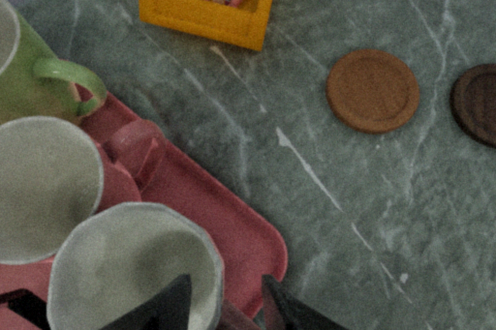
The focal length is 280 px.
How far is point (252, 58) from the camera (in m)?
0.293
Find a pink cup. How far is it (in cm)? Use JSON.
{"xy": [16, 216], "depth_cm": 19.1}
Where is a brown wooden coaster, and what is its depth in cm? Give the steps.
Pixel: (365, 100)
Endpoints: (339, 59), (404, 123)
Size in pixels = √((404 - 339)² + (123 - 59)²) = 91 px
Actual size ≈ 9.0 cm
Distance = focal length · actual size / size in pixels = 280 · 9.0 / 91 = 27.7 cm
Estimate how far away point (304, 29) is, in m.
0.302
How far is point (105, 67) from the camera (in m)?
0.289
